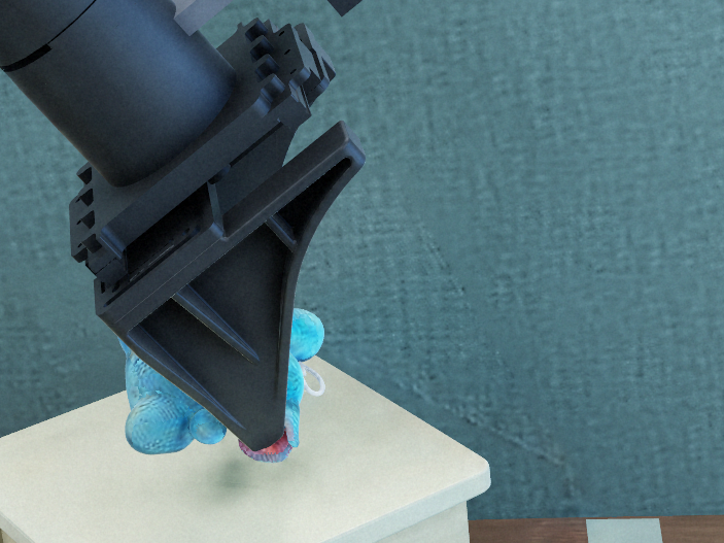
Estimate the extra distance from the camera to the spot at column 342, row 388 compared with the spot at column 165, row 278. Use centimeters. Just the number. 15.2
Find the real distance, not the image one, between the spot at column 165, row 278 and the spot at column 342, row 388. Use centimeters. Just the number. 16.7
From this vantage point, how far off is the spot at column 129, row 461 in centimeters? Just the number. 87.7
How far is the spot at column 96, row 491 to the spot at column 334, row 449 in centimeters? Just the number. 8.8
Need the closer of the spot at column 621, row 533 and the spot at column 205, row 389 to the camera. spot at column 205, row 389
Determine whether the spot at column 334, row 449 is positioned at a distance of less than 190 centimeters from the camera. Yes.
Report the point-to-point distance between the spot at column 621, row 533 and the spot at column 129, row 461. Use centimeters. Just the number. 22.8
